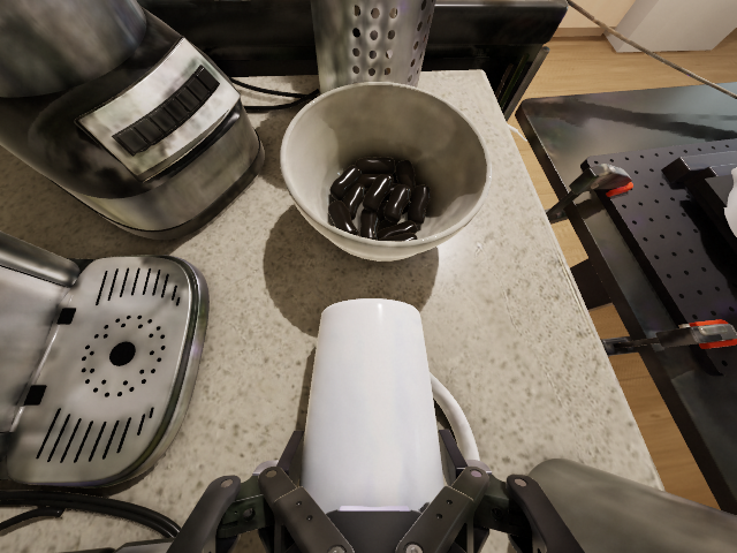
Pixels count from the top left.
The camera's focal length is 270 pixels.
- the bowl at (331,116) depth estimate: 9.1in
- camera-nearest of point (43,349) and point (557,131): Point (43,349)
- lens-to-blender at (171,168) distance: 8.2in
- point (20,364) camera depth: 7.1in
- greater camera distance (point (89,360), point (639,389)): Point (639,389)
